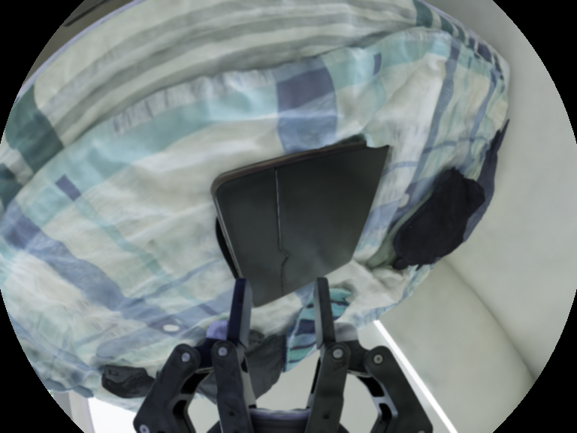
- What's the depth to the black clothing at column 436, row 221, in mm? Number only.
= 389
- Tell me the distance between the black tablet at column 297, row 225 and the black clothing at column 436, row 221. I need it in mm. Number only.
= 362
- How far from the camera would you say pixel column 359, row 245 is, in mm? Number only.
= 403
- Identify the one closer to the camera: pixel column 454, row 255 or the black tablet at column 297, row 225.
= black tablet at column 297, row 225
- Taking depth into account, what's the distance between pixel column 454, row 255 and pixel column 282, row 171, in mm? Number only.
= 1621
